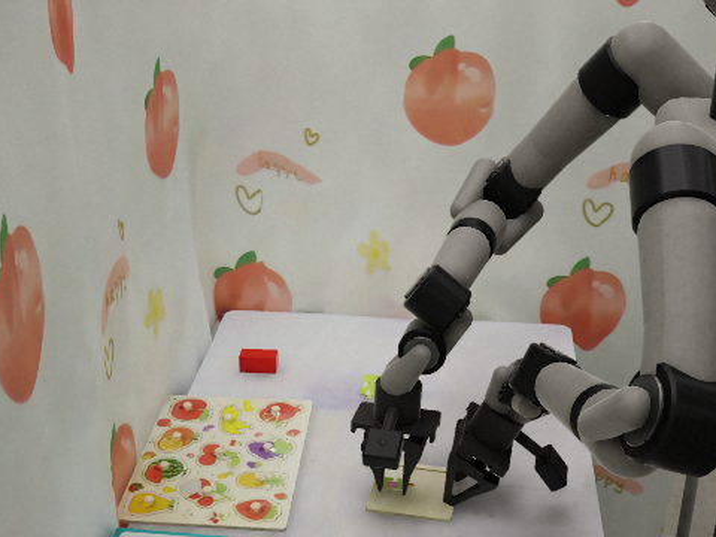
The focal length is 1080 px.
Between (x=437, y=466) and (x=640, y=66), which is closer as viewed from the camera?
(x=640, y=66)

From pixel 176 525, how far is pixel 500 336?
65.8cm

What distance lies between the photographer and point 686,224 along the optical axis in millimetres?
944

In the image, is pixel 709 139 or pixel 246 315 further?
pixel 246 315

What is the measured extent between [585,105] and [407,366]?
0.405m

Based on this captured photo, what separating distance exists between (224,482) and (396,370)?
0.288 meters

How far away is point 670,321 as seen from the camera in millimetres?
909

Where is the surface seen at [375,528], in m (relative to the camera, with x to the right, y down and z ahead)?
(0.021, 0.315, 1.305)

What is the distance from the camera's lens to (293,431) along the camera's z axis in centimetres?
148.1

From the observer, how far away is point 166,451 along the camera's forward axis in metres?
1.439

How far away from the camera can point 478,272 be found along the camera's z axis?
1.321 metres

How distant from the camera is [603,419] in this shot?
0.918m

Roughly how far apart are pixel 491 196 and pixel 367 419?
354 millimetres

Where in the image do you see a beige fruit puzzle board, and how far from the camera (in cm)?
(223, 473), 139.5 cm

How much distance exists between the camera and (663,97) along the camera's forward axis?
1.295 meters

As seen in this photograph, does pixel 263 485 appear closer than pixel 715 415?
No

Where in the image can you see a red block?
[260,364]

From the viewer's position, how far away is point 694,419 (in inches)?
34.03

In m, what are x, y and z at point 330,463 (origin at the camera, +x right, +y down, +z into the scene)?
(-0.036, 0.257, 1.427)
